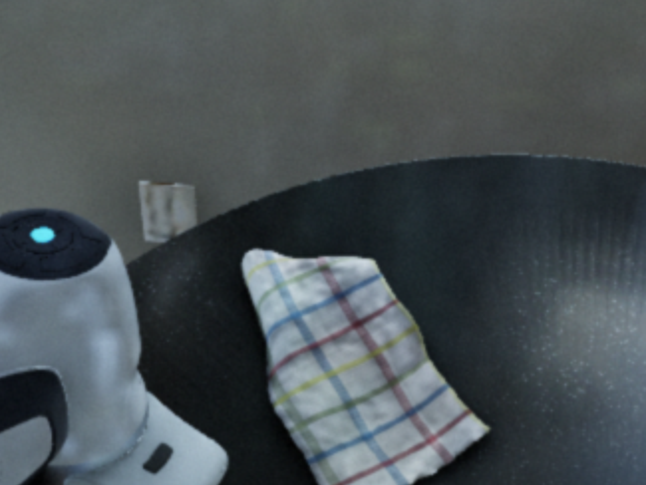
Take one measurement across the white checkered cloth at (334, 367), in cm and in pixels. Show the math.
True size ~ 13.6 cm
Opposite edges: (274, 409), (411, 314)
Size in pixels = sqrt((411 - 274)**2 + (409 - 314)**2) = 167 px
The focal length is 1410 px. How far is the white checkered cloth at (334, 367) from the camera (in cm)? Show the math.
Distance from the camera = focal length * true size / size in pixels = 1410 * 13.6 / 167 = 114.8 cm
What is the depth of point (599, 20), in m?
1.577
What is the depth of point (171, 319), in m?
1.189
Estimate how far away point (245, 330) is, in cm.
118.3
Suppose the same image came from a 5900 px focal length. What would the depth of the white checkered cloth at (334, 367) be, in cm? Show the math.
Distance from the camera = focal length * true size / size in pixels = 5900 * 13.6 / 167 = 480.5 cm
